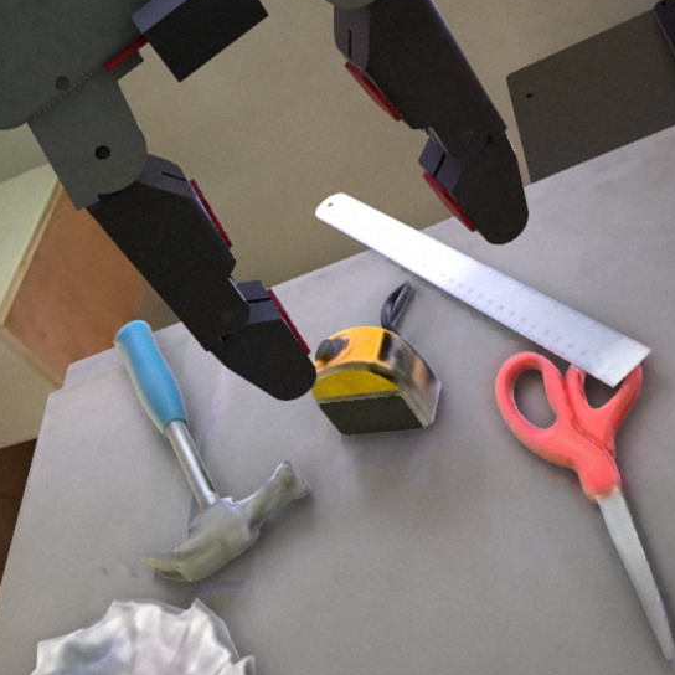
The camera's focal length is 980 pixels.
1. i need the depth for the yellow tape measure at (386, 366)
52 cm.
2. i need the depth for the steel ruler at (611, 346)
51 cm.
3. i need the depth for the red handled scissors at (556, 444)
48 cm.
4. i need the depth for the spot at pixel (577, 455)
47 cm.
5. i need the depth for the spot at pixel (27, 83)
35 cm.
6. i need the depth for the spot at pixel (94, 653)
54 cm.
